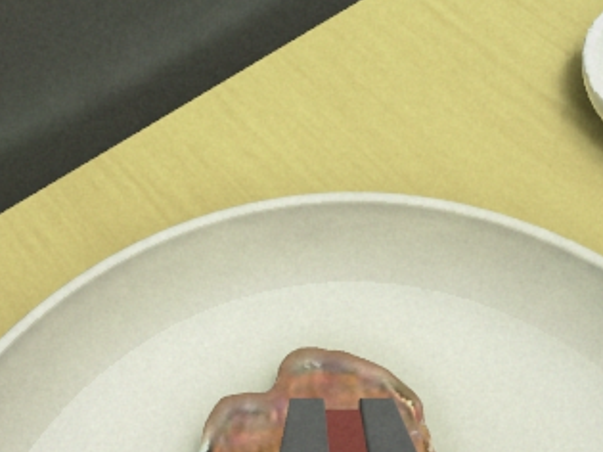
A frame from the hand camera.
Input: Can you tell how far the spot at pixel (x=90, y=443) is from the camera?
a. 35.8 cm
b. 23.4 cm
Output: b. 23.4 cm
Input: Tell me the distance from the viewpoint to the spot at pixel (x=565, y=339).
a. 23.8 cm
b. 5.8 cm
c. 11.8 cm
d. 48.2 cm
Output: a. 23.8 cm
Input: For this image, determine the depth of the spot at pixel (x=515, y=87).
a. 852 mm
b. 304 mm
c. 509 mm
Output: b. 304 mm
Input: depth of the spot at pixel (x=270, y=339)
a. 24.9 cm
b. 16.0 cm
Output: a. 24.9 cm
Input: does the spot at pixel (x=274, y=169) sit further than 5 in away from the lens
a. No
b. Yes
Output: b. Yes
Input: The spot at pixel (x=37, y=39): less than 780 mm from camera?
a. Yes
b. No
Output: a. Yes
